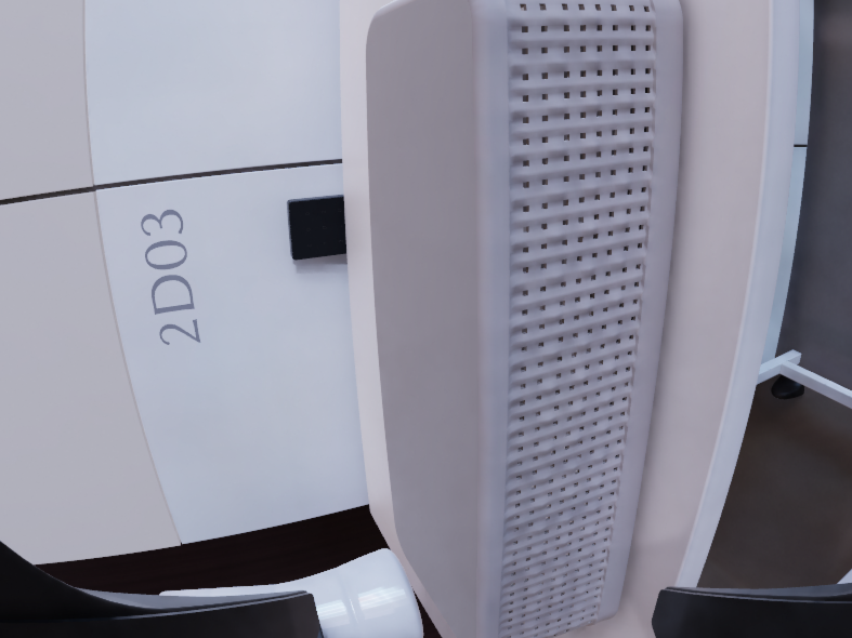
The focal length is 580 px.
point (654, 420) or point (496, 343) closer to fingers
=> point (496, 343)
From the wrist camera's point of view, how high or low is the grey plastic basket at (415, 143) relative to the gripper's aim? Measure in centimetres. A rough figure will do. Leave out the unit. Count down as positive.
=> -9
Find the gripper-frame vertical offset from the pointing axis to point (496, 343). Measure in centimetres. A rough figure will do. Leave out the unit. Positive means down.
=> -5
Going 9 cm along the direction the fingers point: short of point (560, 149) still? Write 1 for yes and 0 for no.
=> 0
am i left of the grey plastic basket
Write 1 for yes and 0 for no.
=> 0
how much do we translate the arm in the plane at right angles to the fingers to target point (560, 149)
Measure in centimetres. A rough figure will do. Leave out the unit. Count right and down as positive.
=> +2, -9
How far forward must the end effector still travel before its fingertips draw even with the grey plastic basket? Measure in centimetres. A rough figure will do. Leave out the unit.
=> 8
